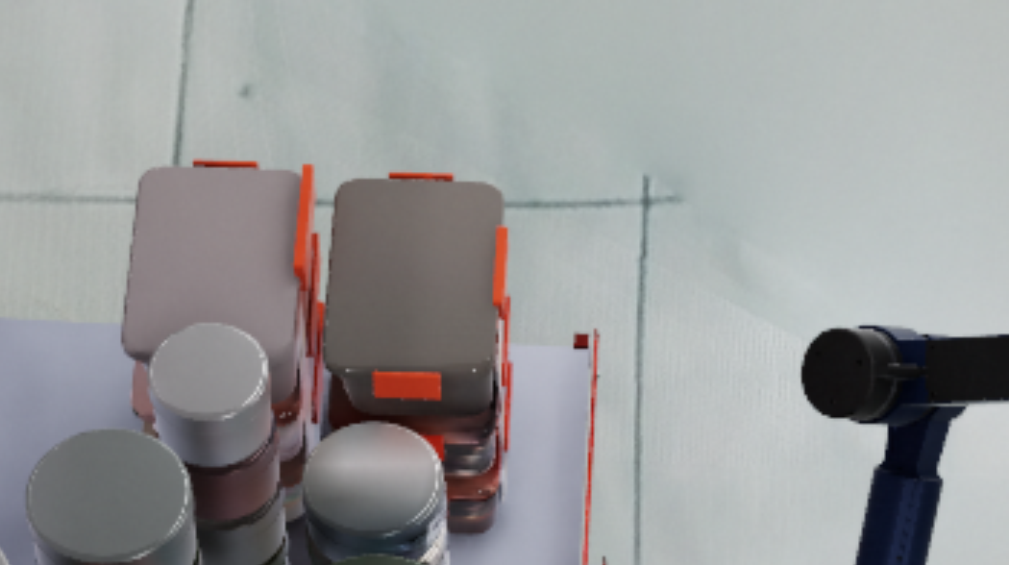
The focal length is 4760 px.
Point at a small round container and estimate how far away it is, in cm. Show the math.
Position in the image: (367, 468)
Endpoints: (302, 493), (443, 488)
Apparent span = sqrt((443 - 302)^2 + (493 - 488)^2) = 141 px
Real span: about 10.4 cm
Depth = focal length * real span / apparent span = 4760 * 10.4 / 141 = 351.1 cm
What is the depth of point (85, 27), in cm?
565.6
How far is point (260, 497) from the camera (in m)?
3.582
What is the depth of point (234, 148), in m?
5.570
